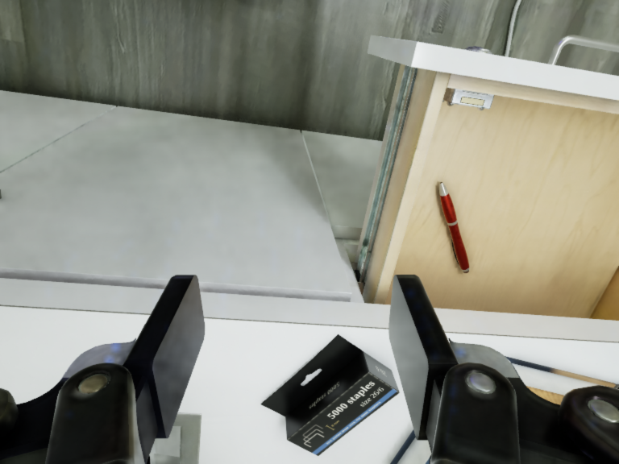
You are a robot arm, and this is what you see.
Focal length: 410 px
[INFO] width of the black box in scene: 76 mm
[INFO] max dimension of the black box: 113 mm
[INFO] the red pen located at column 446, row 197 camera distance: 486 mm
